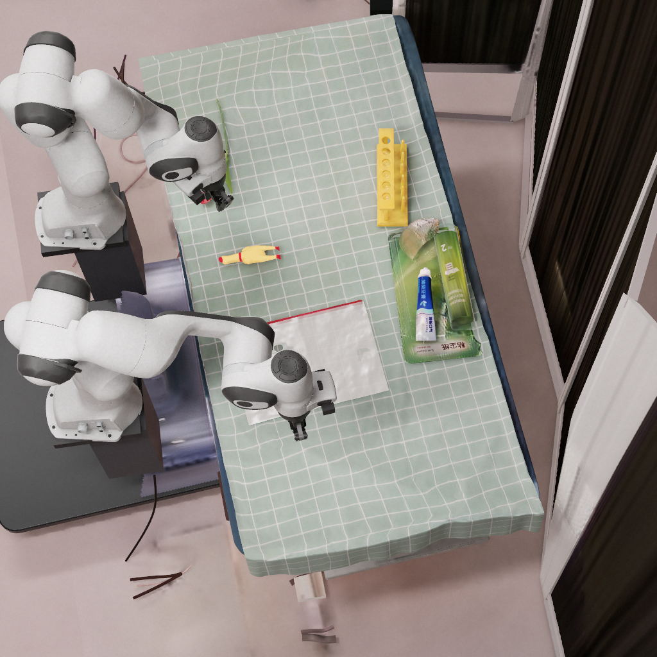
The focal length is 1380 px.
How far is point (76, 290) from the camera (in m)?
2.567
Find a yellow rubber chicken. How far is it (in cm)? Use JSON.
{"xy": [251, 253], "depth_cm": 336.2}
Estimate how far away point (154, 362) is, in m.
2.569
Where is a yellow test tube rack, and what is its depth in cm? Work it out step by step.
Location: (390, 178)
Edges: (391, 128), (392, 226)
Apparent size = sqrt((392 - 391)**2 + (226 - 128)**2) = 98 px
True size ~ 24.5 cm
Depth = focal length * true size / apparent size = 1380 * 24.5 / 98 = 345.0 cm
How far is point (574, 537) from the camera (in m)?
3.196
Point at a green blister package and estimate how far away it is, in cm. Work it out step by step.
Location: (449, 293)
Edges: (424, 218), (443, 359)
Apparent size = sqrt((443 - 424)**2 + (359 - 218)**2) = 142 px
True size ~ 35.9 cm
Depth = focal length * true size / apparent size = 1380 * 35.9 / 142 = 348.9 cm
